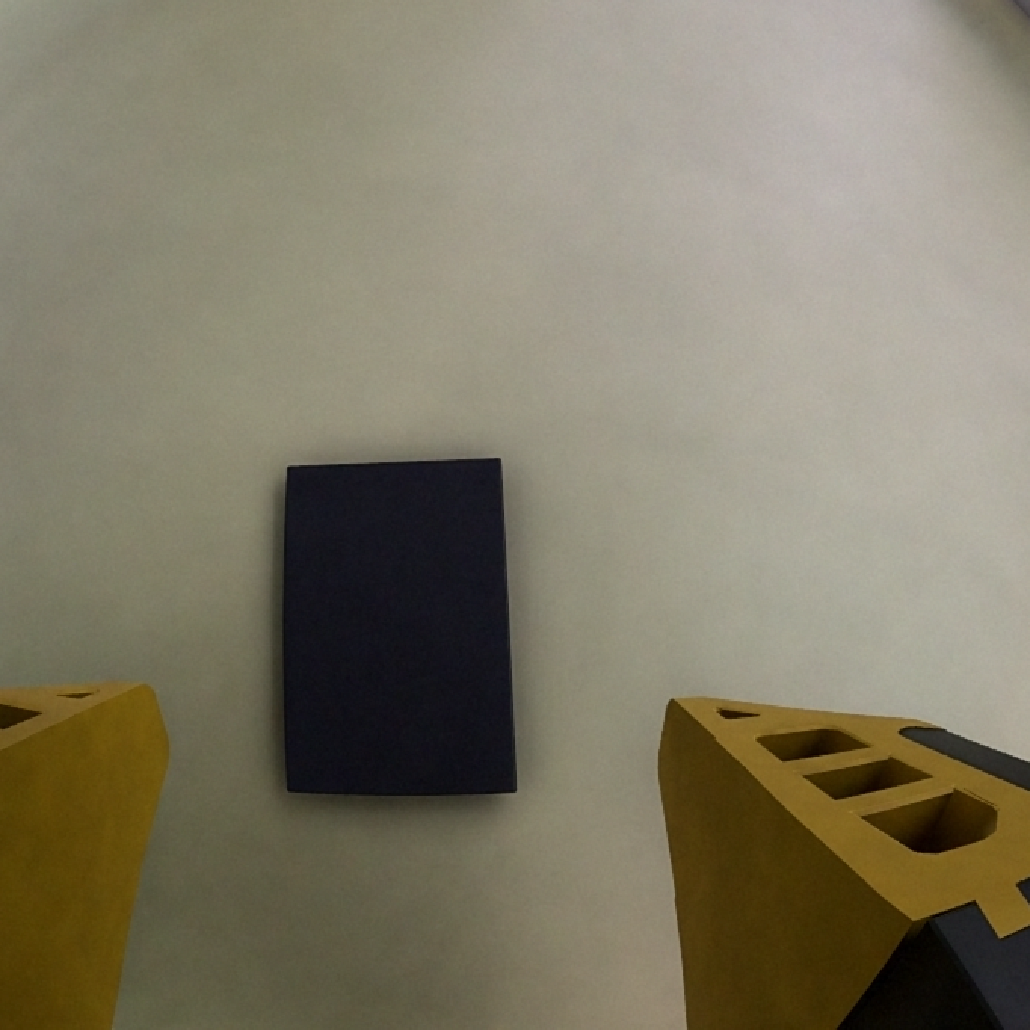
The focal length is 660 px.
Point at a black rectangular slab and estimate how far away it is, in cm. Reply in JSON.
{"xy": [370, 677], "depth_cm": 12.8}
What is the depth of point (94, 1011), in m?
0.05
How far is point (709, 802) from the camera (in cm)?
6.4
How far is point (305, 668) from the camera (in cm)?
12.8
